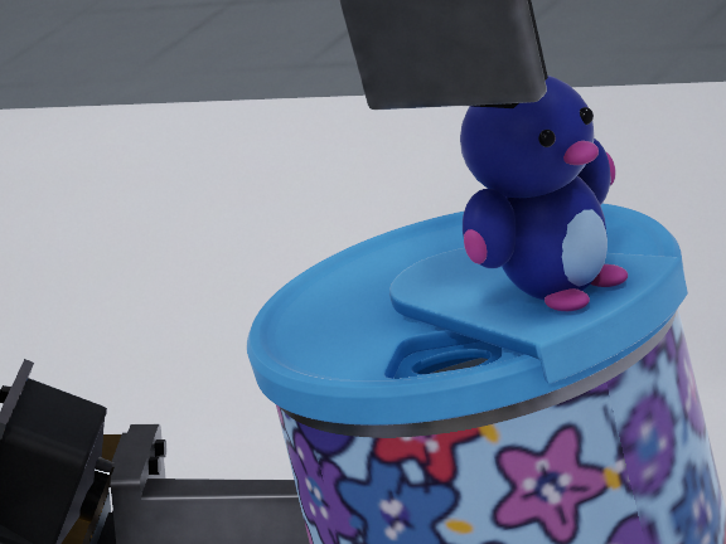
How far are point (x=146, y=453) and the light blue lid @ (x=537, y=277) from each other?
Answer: 5.3 inches
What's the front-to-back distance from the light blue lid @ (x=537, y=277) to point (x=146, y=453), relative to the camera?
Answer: 4.2 inches
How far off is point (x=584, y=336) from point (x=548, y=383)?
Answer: 0.4 inches
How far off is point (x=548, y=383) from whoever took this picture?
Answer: 21.0 inches
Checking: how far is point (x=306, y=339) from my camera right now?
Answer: 22.3 inches
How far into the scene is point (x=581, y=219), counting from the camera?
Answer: 21.1 inches
